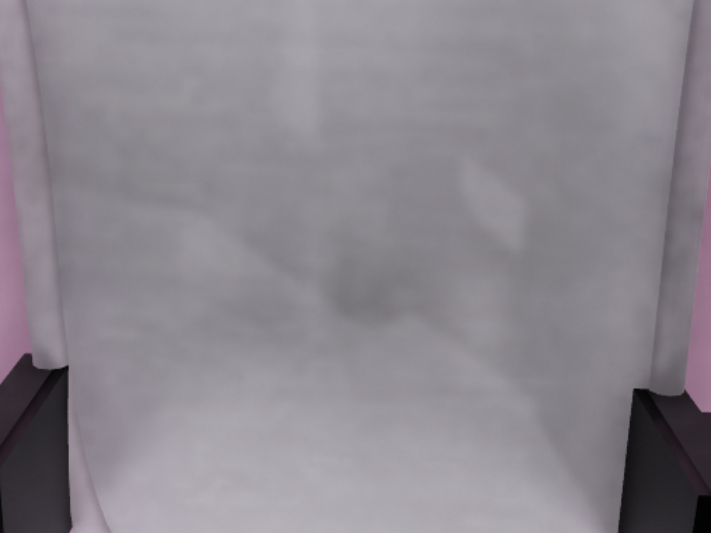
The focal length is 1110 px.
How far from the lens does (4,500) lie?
0.11 metres

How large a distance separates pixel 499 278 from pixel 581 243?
11 mm

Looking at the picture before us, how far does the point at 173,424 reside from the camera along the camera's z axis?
142 millimetres

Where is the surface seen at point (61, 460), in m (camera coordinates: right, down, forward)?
(-0.037, 0.024, 0.138)

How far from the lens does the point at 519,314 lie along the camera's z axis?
0.14 m

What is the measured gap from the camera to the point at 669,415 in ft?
0.43

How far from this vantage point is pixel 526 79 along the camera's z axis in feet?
0.43

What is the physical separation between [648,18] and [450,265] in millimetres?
37

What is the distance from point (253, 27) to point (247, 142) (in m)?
0.01

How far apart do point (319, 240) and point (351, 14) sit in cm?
2.7

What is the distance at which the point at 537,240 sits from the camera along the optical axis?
0.14m

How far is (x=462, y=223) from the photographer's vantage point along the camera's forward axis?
0.14 meters

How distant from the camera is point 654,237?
5.34 inches

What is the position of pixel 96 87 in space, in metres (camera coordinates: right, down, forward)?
(-0.031, -0.021, 0.133)

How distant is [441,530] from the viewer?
0.470 feet

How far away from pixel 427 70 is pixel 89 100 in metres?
0.04

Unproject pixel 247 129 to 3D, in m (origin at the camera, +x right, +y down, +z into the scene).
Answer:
(-0.013, -0.016, 0.133)

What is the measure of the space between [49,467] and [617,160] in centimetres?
7.7
